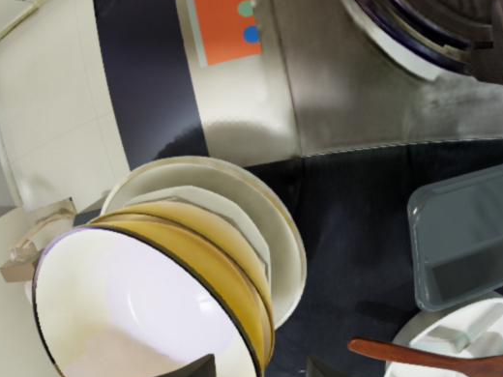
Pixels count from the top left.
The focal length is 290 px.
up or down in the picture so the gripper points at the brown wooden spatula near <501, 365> down
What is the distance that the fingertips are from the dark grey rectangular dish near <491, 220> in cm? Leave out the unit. 25.1
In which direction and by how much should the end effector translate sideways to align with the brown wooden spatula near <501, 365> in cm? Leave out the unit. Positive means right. 30.4
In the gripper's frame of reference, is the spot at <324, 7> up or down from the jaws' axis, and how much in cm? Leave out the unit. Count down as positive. -21.4
